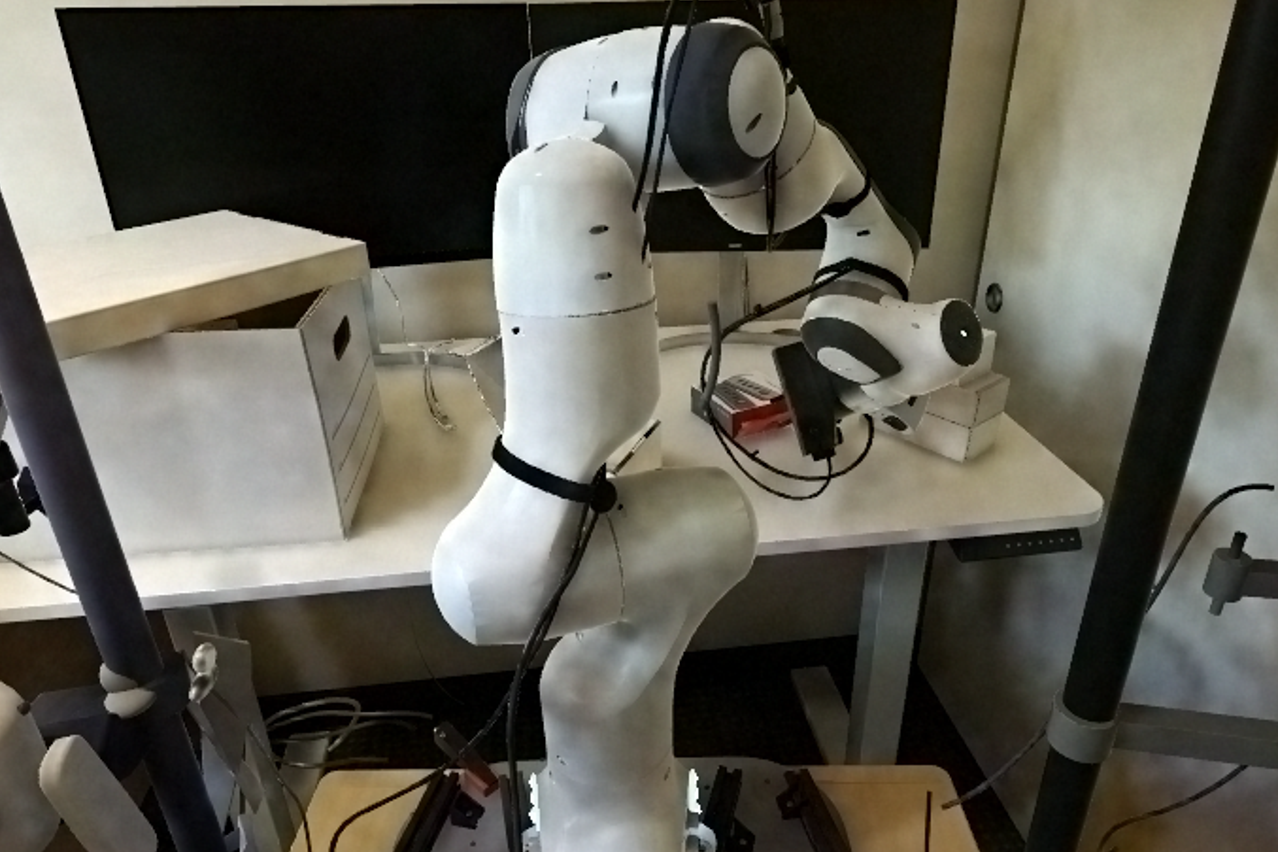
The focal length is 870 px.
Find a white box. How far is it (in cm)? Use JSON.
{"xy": [950, 401], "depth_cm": 115.0}
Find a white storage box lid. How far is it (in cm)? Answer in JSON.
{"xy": [133, 293], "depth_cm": 88.8}
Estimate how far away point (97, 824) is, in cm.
51.6
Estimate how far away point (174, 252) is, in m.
1.04
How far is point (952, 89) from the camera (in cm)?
154.5
